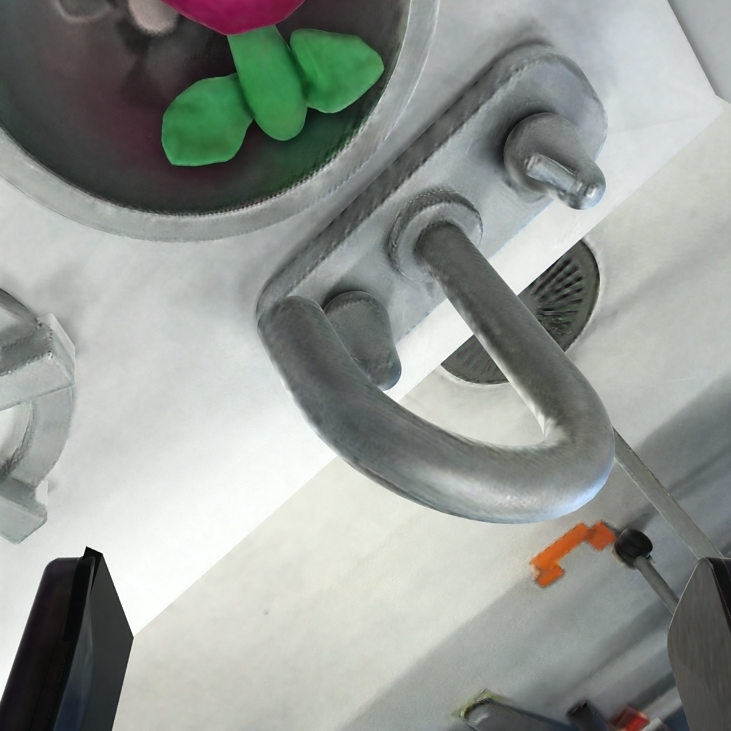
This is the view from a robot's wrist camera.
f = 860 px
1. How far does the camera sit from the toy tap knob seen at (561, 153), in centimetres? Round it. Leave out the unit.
29
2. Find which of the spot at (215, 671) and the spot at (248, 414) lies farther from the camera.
spot at (215, 671)
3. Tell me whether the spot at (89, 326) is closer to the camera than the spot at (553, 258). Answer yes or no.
Yes
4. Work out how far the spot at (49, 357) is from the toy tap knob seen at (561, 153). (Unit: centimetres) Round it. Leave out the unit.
19
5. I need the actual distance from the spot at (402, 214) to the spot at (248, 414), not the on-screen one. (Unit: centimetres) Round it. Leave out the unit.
12
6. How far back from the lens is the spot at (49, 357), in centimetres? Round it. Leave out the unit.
30
